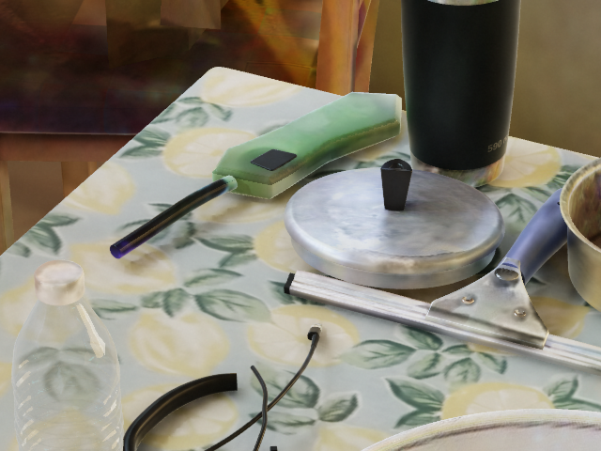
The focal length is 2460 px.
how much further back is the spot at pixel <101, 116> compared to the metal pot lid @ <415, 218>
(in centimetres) 92 cm
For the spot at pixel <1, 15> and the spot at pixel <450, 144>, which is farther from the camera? the spot at pixel <1, 15>
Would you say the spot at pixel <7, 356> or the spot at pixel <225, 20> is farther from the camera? the spot at pixel <225, 20>
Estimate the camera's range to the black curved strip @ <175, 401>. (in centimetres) 159 cm
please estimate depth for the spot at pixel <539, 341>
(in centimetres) 164 cm
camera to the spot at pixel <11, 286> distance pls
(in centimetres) 173 cm
